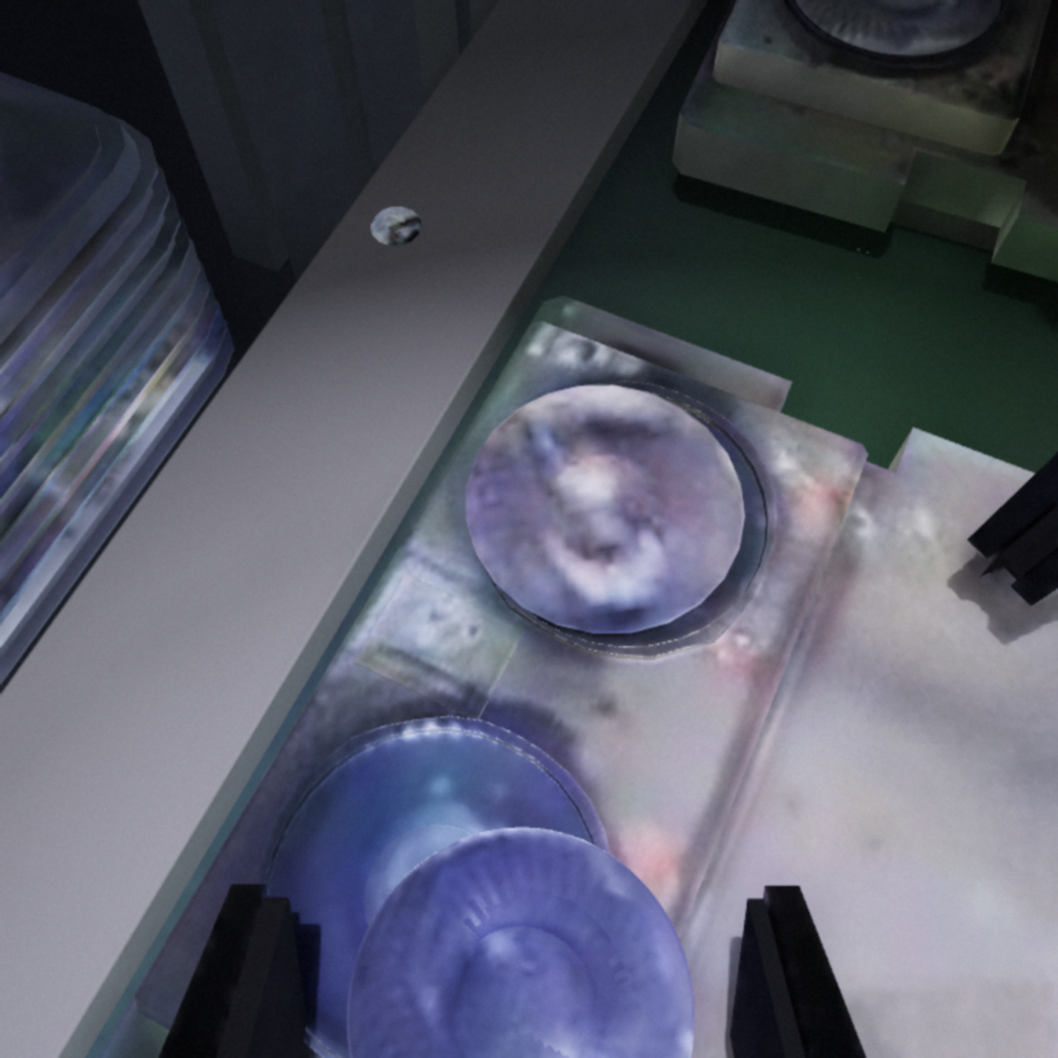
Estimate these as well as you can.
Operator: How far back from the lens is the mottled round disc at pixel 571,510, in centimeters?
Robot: 16.7
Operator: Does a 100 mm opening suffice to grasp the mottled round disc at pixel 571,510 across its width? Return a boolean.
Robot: True
